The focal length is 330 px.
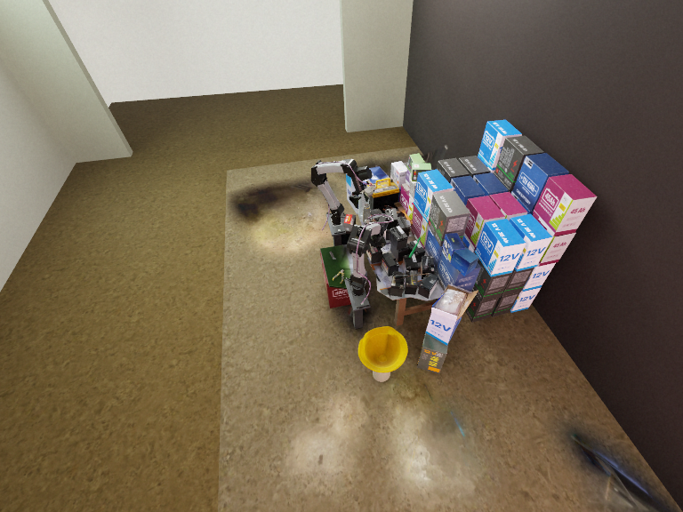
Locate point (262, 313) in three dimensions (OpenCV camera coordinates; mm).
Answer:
(-506, 381, 2299)

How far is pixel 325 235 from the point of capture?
2.78 metres

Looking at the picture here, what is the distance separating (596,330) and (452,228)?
38.40 inches

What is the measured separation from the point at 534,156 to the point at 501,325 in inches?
42.26

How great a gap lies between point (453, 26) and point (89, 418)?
349.6 centimetres

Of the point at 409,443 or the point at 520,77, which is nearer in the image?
the point at 409,443

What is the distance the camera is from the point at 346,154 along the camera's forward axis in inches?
143.77

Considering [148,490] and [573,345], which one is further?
[573,345]

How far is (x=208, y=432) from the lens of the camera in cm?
181.5

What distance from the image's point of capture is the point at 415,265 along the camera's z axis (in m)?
1.93

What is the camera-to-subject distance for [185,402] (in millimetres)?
1934

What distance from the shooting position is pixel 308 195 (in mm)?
3175

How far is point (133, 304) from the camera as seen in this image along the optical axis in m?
2.42

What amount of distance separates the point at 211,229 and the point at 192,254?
0.945 ft

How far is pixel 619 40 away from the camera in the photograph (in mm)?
1294

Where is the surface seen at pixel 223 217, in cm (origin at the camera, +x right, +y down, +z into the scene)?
(-98.8, -33.3, 300.8)

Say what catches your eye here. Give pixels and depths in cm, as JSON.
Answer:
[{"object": "open carton", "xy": [444, 333], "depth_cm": 171.0}, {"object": "large yellow funnel", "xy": [383, 346], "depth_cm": 181.6}, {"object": "dark grey carton", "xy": [448, 215], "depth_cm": 166.3}, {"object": "blue carton", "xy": [426, 191], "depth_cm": 187.6}]
